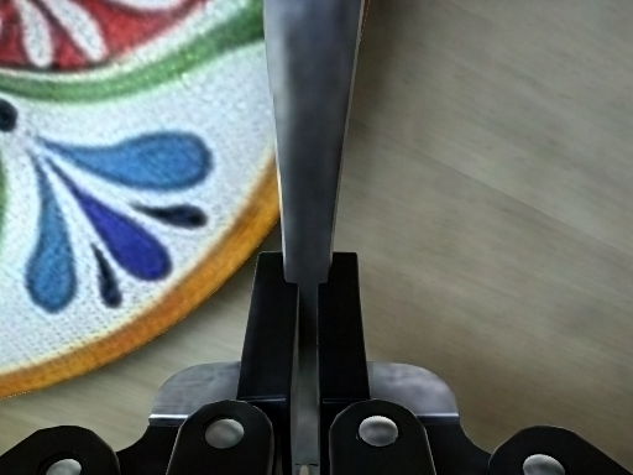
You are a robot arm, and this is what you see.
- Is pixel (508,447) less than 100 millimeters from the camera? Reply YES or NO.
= YES
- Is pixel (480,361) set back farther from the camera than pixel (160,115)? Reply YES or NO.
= YES
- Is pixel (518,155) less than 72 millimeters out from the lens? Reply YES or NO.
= NO
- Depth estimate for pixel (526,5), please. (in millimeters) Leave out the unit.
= 153
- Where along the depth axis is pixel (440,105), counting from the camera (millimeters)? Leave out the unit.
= 165
